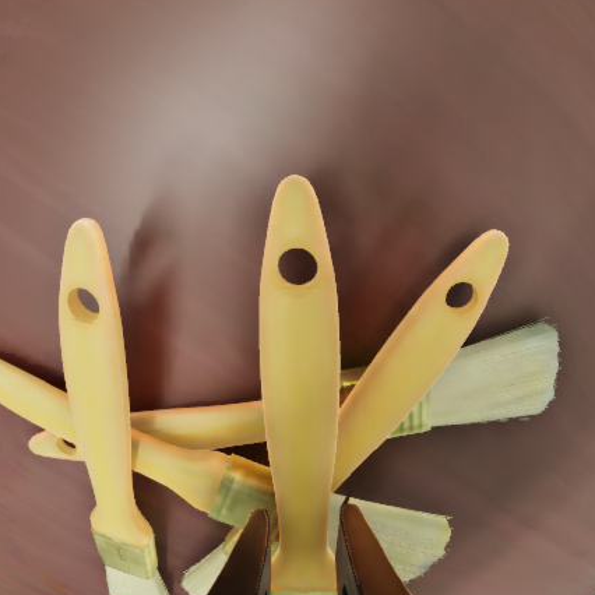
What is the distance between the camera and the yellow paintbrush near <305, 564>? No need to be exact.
9 centimetres
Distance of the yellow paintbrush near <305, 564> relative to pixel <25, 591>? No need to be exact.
18 centimetres
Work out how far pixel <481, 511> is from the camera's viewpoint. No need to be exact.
14 centimetres
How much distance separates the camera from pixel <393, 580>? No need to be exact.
6 centimetres
